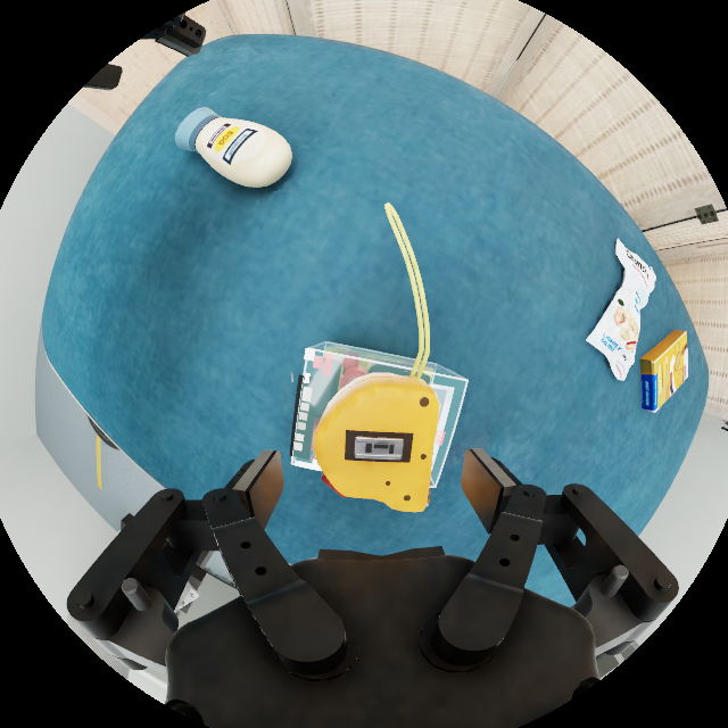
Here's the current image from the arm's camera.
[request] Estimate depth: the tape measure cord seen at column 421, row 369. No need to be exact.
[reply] 6 in.
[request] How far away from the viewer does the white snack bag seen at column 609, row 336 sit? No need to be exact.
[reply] 9 in.
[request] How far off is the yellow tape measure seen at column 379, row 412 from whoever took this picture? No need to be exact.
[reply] 5 in.
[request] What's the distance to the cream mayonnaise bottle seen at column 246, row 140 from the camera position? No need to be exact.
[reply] 7 in.
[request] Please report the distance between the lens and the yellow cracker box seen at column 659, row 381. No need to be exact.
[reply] 9 in.
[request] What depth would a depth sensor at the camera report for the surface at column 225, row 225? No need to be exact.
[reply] 9 in.
